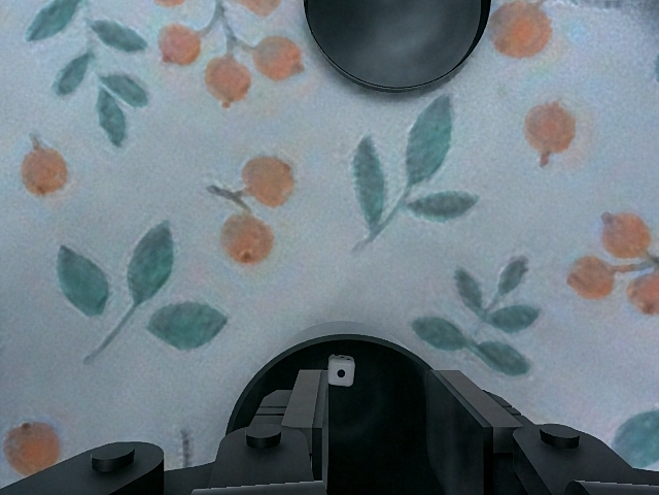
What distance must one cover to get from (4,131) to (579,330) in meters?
0.29

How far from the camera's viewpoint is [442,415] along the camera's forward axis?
92 mm

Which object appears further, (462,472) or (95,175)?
(95,175)

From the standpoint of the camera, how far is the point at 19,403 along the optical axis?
206 mm

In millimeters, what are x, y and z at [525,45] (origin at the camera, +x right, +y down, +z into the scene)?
(94, -96, 210)

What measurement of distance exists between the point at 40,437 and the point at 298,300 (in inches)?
5.37

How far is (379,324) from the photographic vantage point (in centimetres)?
20.8

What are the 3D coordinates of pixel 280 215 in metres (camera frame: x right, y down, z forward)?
(-0.023, -0.015, 0.208)

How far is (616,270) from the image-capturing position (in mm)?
208

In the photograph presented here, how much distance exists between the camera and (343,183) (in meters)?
0.21

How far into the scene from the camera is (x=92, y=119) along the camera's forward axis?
0.21m

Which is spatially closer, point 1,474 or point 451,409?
point 451,409

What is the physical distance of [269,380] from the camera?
18.8 centimetres

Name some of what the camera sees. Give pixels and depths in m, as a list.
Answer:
- die (341,363): 0.193 m

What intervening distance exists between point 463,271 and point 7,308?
0.707 feet

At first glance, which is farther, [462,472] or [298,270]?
[298,270]

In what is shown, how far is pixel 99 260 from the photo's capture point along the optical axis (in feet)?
0.68

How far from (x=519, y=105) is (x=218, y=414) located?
0.669ft
